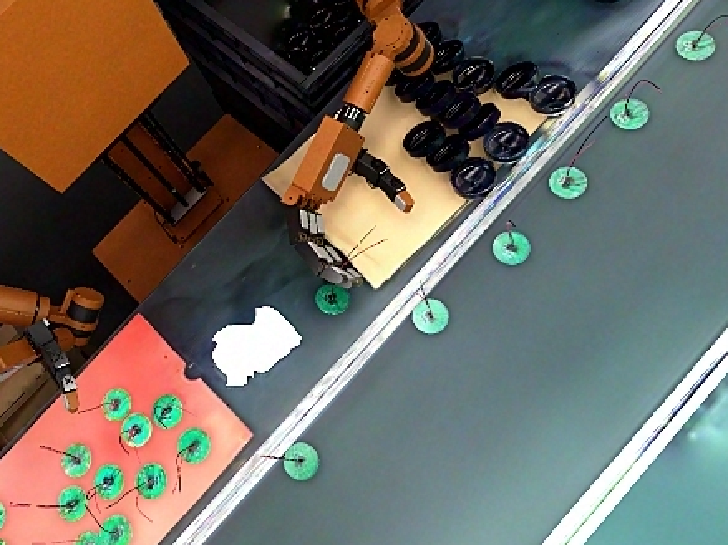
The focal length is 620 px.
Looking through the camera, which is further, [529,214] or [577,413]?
[529,214]

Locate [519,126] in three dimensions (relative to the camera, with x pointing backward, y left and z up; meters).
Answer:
(-1.150, -0.263, 0.258)

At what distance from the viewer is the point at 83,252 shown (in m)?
2.073

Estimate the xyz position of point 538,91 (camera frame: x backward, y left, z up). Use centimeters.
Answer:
(-119.6, -30.6, 33.0)

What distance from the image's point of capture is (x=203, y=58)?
161.8 cm

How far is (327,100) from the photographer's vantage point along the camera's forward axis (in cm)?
130.2

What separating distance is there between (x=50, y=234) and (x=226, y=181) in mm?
829

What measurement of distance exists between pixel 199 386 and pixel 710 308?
0.832 metres

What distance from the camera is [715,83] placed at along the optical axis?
46.27 inches

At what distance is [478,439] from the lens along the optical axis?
3.408 ft

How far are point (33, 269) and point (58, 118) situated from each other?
57.87 inches

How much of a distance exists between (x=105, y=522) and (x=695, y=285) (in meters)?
1.042

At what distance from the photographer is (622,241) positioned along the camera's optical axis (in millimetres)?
1110

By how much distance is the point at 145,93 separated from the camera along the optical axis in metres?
0.930

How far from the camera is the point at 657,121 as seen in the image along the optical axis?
45.89 inches

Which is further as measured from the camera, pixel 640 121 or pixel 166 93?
pixel 166 93

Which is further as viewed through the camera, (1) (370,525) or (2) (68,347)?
(2) (68,347)
